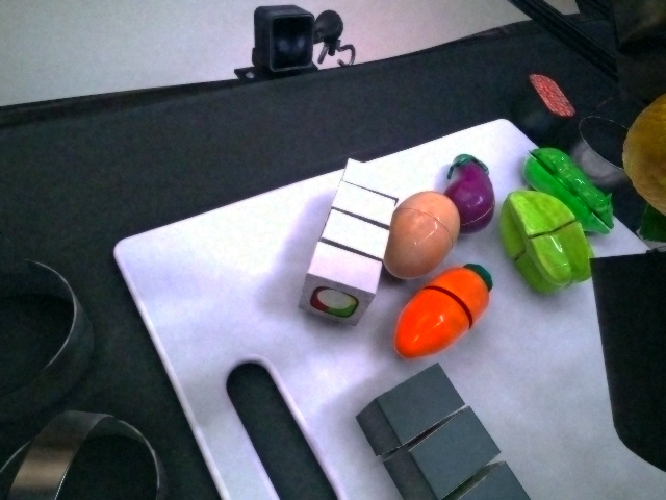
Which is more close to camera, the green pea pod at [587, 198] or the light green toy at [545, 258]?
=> The light green toy
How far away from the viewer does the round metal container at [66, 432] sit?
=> 12.3 centimeters
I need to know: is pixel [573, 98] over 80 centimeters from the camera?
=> No
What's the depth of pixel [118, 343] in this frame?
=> 20.6 centimeters
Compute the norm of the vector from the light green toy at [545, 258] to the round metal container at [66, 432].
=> 25.4 centimeters
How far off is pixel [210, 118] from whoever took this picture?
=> 31.3 centimeters
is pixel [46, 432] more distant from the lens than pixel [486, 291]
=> No
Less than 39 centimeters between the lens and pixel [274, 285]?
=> Yes
